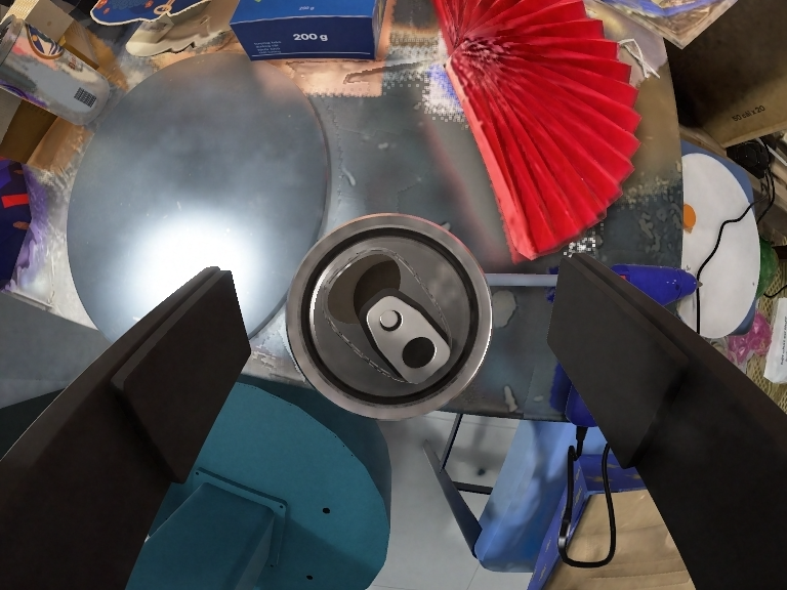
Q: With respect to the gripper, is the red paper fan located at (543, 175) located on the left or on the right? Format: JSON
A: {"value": "right"}
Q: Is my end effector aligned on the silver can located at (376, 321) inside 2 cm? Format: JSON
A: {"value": true}
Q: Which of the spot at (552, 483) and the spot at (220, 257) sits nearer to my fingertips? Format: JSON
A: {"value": "spot at (220, 257)"}
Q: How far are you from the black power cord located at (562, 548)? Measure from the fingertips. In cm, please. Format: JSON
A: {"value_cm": 20.1}
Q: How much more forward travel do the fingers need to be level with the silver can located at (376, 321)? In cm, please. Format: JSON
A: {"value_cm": 0.6}
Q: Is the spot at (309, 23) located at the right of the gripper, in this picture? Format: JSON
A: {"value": false}
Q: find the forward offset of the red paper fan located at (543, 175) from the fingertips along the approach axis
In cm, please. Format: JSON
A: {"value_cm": 14.6}
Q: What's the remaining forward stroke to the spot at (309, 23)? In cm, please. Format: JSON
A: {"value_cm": 15.9}
